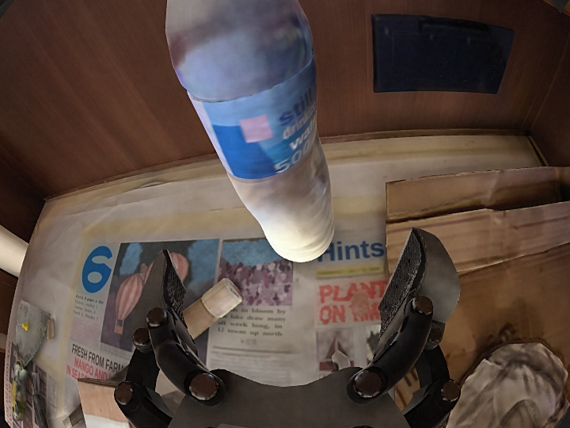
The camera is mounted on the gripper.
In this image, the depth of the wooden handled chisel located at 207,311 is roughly 18 cm.
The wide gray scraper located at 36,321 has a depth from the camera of 24 cm.
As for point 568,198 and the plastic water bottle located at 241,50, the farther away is point 568,198.
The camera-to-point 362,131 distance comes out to 27 cm.
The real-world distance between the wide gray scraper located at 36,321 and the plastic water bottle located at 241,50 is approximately 47 cm.
